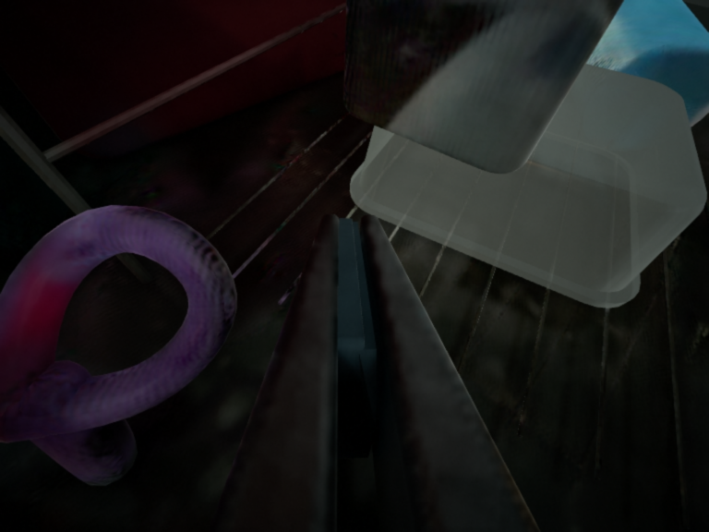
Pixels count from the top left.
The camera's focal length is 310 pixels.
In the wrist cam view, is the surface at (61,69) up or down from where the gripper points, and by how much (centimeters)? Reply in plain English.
From the hand camera's perspective, the surface at (61,69) is offset from the gripper centerline by 5.2cm up.
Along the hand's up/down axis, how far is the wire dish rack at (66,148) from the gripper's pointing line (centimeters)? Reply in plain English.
To bring the jaws onto the wire dish rack at (66,148) vertically in the wrist view, the gripper should travel 2.0cm up.
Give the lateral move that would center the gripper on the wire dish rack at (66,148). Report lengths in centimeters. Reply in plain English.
The TCP must translate sideways to align with the wire dish rack at (66,148), by 10.0cm left.
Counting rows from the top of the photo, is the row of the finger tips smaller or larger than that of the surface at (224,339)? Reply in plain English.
The row number is smaller for the finger tips.
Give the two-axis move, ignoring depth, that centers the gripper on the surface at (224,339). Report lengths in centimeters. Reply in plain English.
Centering the claw on the surface at (224,339) means moving it 3.8cm left and 2.9cm down.
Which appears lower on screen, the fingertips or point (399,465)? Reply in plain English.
In the image, point (399,465) appears lower than the fingertips.
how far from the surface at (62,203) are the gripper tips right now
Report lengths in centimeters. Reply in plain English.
The gap from the gripper tips to the surface at (62,203) is around 20.9cm.
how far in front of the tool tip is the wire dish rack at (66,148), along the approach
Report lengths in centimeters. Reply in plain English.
Moving straight along its axis, the tool tip reaches the level of the wire dish rack at (66,148) after 5.3cm.
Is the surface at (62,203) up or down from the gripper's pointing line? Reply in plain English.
To aim directly at the surface at (62,203), the end effector must shift, in its own frame, down.
